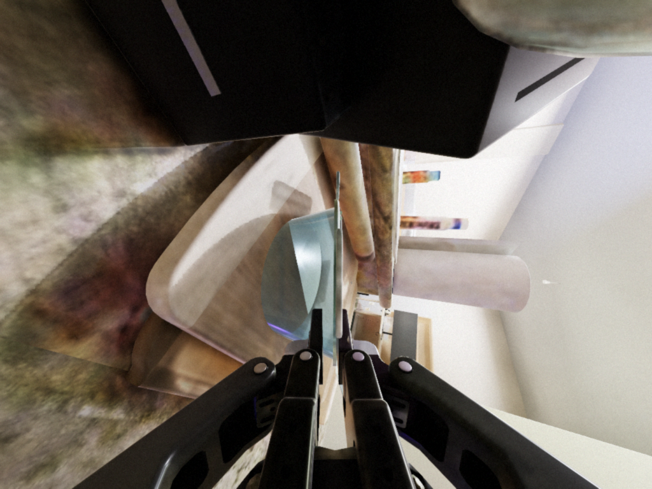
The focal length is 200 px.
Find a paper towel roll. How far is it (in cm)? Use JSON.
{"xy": [437, 269], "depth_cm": 48.1}
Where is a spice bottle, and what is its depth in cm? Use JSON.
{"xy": [427, 177], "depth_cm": 60.5}
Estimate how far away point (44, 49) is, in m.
0.076
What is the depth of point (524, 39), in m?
0.031
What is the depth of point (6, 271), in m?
0.072
